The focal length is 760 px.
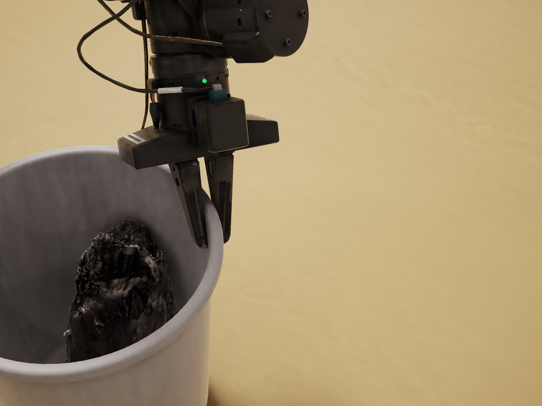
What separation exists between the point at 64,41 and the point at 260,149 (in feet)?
1.294

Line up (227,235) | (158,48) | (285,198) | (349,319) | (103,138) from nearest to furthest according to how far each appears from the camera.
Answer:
(158,48) < (227,235) < (349,319) < (285,198) < (103,138)

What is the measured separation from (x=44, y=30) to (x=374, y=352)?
2.496 ft

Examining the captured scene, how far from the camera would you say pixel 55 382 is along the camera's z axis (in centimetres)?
51.1

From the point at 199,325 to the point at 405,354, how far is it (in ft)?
1.041

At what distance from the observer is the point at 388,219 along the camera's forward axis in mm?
962

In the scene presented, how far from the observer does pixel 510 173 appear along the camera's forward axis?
1024 mm

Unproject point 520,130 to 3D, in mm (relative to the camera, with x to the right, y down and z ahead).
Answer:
(356, -104, 1084)

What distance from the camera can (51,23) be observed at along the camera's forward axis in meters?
1.235

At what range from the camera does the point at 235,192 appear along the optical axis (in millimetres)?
988

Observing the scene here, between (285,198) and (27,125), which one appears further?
(27,125)

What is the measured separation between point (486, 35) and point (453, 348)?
2.013 ft

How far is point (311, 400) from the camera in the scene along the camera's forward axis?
78.9 centimetres

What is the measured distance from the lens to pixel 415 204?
981mm

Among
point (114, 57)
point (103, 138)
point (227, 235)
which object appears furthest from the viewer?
point (114, 57)

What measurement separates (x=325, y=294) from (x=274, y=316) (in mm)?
68

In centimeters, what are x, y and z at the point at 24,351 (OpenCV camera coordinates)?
(-24.3, 14.6, 74.8)

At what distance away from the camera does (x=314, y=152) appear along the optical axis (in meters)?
1.042

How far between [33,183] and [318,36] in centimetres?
68.4

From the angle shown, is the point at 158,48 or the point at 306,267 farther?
the point at 306,267

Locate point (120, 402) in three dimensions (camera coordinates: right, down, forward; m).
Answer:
(-0.113, 0.151, 0.572)

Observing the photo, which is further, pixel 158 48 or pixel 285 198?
pixel 285 198

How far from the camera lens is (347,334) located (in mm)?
844
